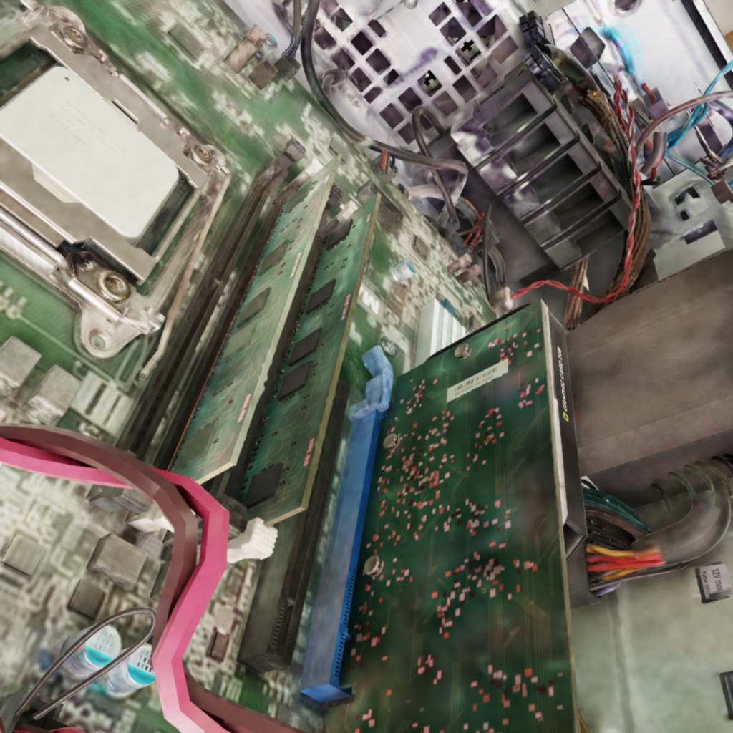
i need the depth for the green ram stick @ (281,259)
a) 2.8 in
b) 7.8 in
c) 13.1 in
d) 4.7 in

b

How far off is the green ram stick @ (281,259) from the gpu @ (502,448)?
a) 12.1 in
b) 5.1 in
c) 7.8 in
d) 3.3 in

d

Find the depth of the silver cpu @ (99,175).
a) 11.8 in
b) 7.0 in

b

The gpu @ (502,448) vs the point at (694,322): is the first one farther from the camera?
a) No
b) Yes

a

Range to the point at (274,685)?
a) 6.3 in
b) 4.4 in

a

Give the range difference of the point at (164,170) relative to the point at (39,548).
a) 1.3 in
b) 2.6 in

b

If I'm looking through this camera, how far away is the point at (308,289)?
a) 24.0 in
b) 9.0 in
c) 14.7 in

b

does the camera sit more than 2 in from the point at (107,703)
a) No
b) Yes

b

